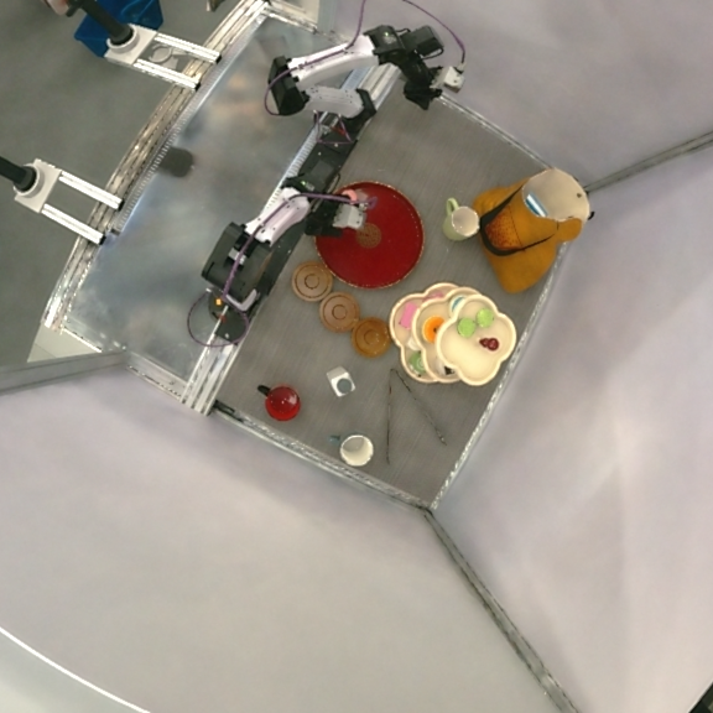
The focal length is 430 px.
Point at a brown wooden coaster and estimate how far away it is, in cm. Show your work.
Location: (373, 328)
Edge pixels: (357, 323), (385, 351)
Span in the image = √((385 - 357)² + (351 - 323)²) = 40 px
True span ≈ 10.9 cm
Distance from the camera = focal length · true span / span in the image = 430 · 10.9 / 40 = 117.2 cm
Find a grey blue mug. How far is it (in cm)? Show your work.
Location: (362, 447)
Edge pixels: (342, 433), (366, 461)
Span in the image = √((366 - 342)² + (461 - 433)²) = 37 px
True span ≈ 9.7 cm
Distance from the camera = focal length · true span / span in the image = 430 · 9.7 / 37 = 112.7 cm
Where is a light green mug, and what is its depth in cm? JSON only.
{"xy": [456, 220], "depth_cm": 116.4}
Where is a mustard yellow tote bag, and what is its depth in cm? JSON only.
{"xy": [526, 245], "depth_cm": 100.6}
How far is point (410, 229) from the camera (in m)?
1.159
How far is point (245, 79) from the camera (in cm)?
109.0
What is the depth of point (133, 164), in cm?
108.9
